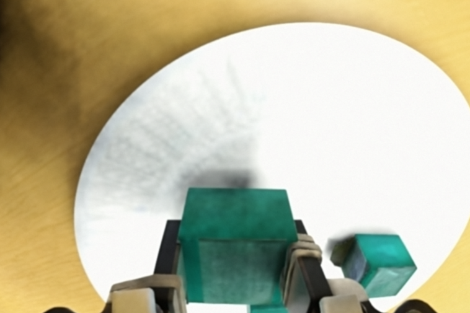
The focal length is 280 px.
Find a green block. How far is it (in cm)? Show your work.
Pixel: (227, 268)
Opposite edges: (181, 246), (288, 246)
Span in the image = 288 - 181 = 107 px
Physical span ≈ 3.3 cm
Depth = focal length × physical span / span in the image = 280 × 3.3 / 107 = 8.6 cm
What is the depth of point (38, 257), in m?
0.167
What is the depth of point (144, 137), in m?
0.098
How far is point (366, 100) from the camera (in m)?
0.092
